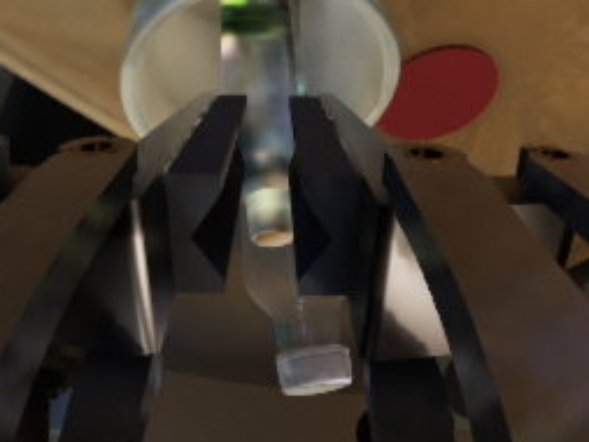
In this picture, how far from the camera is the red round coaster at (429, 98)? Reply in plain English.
28.7 centimetres from the camera.
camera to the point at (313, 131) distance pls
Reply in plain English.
I'd estimate 8.3 centimetres.
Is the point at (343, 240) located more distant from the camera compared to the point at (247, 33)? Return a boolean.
false
